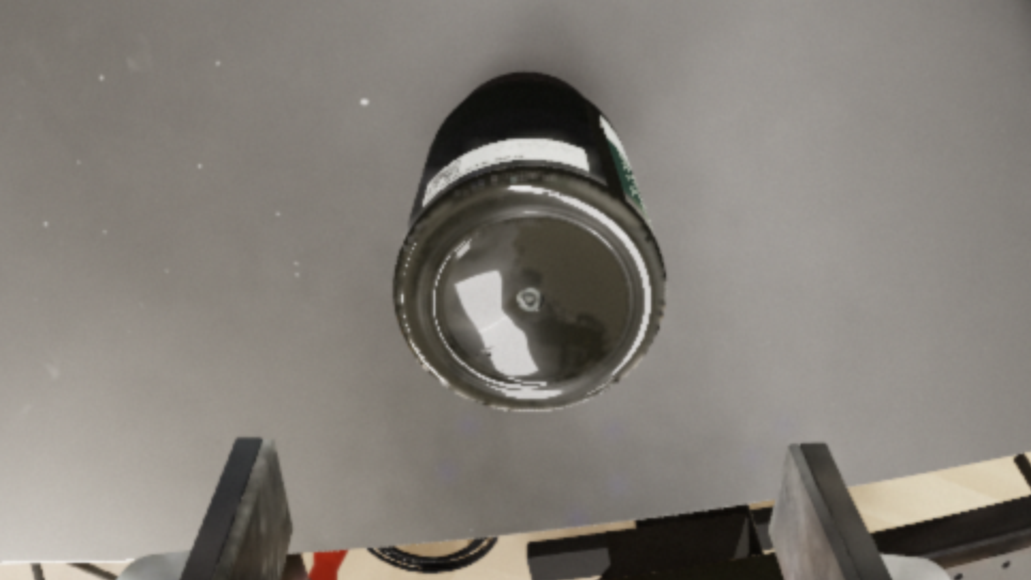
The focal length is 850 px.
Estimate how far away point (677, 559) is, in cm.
51.6
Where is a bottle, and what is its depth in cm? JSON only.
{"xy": [479, 261], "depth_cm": 18.9}
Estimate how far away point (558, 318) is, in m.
0.198
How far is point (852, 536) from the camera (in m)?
0.117
